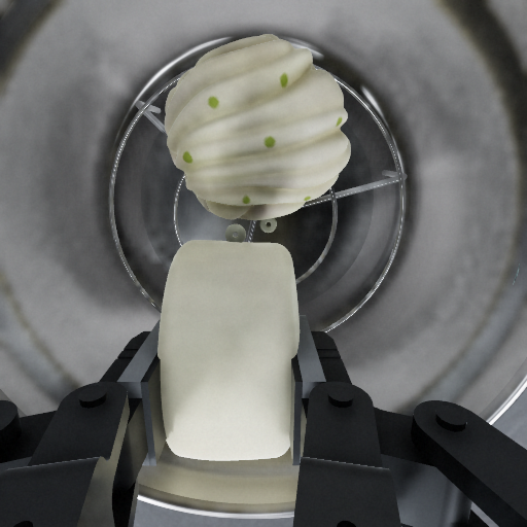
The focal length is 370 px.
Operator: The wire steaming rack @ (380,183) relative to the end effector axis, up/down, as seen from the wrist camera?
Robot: 4.7 cm up
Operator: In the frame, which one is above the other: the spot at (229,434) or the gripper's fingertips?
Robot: the gripper's fingertips
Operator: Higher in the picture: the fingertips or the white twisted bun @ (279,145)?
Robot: the white twisted bun @ (279,145)
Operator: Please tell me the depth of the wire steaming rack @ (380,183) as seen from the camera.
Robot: 13.4 cm
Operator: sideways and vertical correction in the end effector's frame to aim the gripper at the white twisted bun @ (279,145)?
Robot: 1.3 cm to the right / 5.9 cm up
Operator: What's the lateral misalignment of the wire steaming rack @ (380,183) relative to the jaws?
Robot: 5.1 cm to the right
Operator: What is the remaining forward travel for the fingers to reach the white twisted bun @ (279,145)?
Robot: 0.5 cm
